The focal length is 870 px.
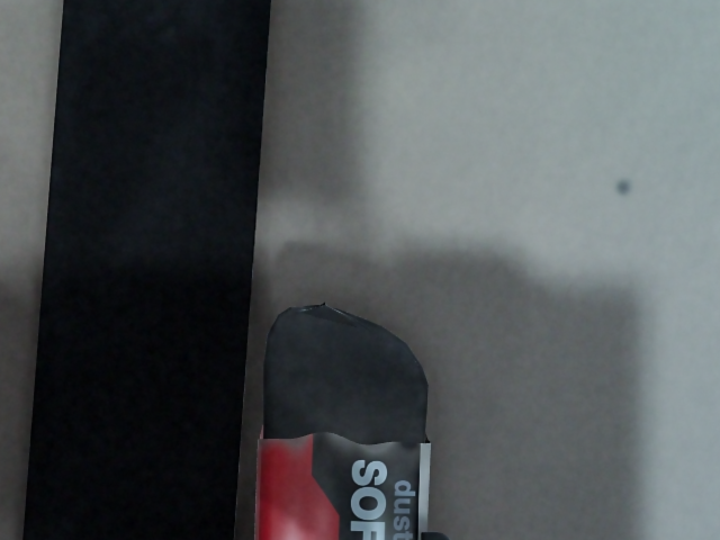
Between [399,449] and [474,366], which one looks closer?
[399,449]

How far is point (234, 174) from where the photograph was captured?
0.439 ft

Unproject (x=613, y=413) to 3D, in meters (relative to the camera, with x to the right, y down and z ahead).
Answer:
(0.040, 0.022, 0.137)

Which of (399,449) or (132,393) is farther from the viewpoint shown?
(132,393)

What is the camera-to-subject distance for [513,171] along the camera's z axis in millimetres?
137

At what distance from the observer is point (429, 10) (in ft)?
0.451

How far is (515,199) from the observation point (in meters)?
0.137

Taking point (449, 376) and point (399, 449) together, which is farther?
point (449, 376)

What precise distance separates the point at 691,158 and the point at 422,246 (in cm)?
4.5

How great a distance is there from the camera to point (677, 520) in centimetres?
13.7

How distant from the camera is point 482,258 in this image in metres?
0.137

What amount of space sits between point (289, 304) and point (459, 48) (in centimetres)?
4.8

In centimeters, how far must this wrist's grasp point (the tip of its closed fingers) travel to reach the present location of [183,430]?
3.6

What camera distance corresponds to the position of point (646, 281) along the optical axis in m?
0.137

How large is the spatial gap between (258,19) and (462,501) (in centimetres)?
8.1

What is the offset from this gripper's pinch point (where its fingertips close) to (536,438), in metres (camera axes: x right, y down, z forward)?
(0.030, -0.013, 0.026)

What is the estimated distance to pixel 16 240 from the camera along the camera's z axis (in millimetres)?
135

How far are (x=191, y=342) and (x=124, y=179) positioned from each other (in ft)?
0.089

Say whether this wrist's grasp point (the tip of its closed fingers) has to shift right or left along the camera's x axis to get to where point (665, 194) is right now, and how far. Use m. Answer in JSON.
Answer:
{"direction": "right", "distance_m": 0.051}

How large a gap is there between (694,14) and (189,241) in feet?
0.287

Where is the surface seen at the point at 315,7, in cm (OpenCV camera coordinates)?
(-0.7, -4.1, 13.7)

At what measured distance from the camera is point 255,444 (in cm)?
13.5

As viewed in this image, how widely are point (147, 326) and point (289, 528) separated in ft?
0.141

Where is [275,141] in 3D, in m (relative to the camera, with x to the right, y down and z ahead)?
(-0.013, -0.020, 0.136)
